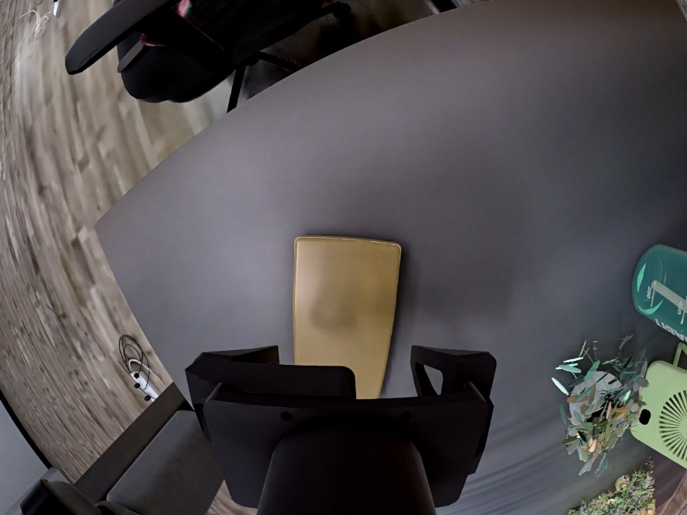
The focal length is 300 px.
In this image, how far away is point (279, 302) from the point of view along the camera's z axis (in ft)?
0.825

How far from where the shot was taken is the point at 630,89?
0.556 feet

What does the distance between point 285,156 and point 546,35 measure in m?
0.258

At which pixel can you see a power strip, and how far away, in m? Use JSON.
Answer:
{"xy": [141, 383], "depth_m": 1.265}

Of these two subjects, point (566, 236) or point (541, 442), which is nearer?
point (566, 236)

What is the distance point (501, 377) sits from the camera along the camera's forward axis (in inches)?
9.69

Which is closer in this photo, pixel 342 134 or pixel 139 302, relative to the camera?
pixel 342 134

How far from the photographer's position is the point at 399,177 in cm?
21.9

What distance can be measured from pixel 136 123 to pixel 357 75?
1.261 metres

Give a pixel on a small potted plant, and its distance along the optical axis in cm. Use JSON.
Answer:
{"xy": [608, 398], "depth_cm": 19.4}

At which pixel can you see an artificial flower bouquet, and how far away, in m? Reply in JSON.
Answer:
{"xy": [575, 511], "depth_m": 0.283}

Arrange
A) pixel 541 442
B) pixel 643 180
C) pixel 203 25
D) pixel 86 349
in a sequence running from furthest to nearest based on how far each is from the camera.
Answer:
pixel 86 349 → pixel 203 25 → pixel 541 442 → pixel 643 180

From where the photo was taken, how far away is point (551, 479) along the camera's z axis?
27.5 cm

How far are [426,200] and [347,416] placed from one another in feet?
0.566

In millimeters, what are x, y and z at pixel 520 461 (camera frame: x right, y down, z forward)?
(218, 251, 269)

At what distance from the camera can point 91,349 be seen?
52.04 inches

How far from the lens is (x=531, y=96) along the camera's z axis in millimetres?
191

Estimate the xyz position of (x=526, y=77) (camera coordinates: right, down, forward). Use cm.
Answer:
(15.1, -14.8, 18.8)

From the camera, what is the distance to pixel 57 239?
118.6 centimetres

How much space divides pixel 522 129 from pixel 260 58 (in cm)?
87.5
